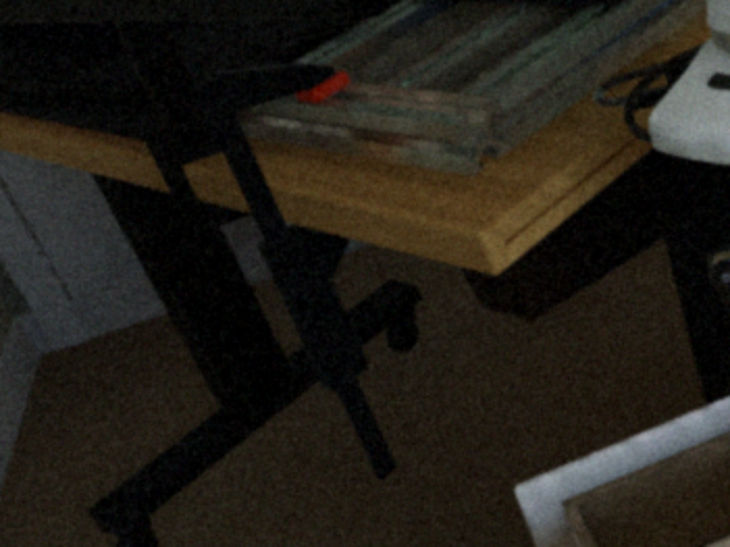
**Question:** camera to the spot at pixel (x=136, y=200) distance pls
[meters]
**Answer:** 1.79

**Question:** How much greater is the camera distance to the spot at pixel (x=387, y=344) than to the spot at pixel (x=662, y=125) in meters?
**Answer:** 1.67

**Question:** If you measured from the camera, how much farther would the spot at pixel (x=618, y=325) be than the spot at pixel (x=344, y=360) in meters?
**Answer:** 1.09

